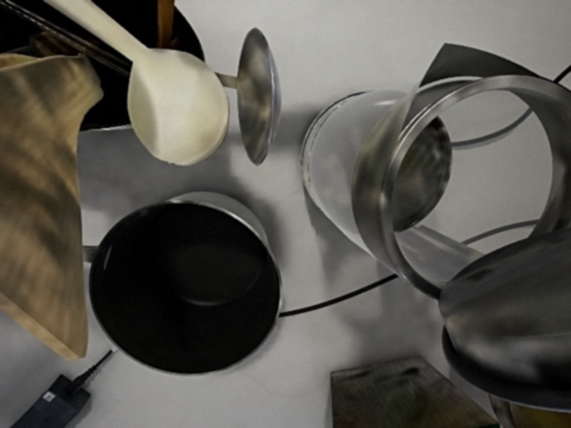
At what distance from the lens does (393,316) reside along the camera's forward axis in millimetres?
445

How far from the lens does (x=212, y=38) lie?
35.2cm

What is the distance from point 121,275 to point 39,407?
0.765 feet

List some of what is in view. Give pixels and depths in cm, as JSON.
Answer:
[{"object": "steel spoon", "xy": [262, 129], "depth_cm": 18.3}, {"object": "white spoon", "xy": [169, 98], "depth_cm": 22.3}, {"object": "small pot", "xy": [200, 292], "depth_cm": 41.6}]

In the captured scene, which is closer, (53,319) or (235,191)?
(53,319)

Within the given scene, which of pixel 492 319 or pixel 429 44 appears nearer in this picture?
pixel 492 319

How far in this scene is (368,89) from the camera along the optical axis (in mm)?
373

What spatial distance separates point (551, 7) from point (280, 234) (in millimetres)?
395

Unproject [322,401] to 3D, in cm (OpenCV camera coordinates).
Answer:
(5.3, 26.8, 47.0)

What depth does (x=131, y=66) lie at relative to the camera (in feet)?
0.739

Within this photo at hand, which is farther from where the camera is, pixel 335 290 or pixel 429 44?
pixel 335 290

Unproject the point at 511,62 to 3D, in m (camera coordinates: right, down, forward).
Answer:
(0.104, -0.070, 0.152)

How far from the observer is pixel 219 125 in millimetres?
205

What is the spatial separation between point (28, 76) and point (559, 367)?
27.3cm

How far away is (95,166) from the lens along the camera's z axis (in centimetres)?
37.6

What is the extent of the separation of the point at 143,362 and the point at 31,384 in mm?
250

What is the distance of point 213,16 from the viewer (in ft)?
1.138

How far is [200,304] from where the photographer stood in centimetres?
41.6
